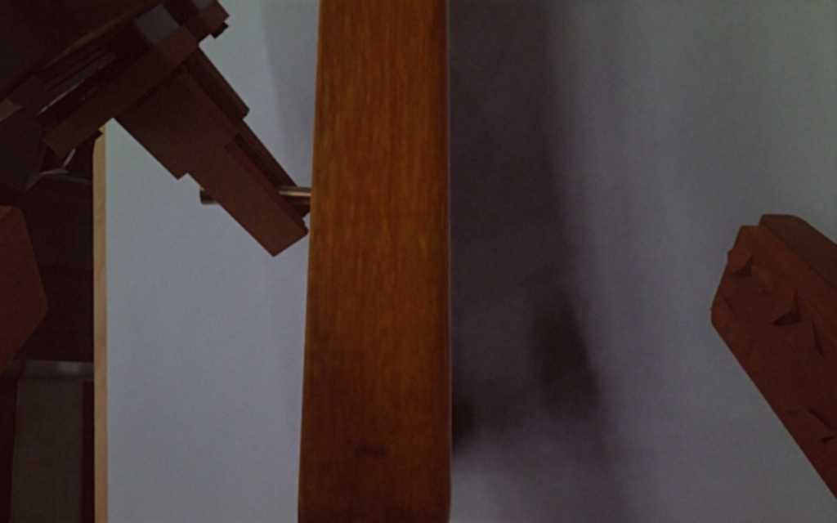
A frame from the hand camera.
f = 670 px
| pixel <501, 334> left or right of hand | right |
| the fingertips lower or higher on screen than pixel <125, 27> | lower |
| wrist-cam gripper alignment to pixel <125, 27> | 2.2 inches left / 0.2 inches up |
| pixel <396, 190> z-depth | 3.9 inches |
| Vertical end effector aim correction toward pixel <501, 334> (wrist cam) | down |
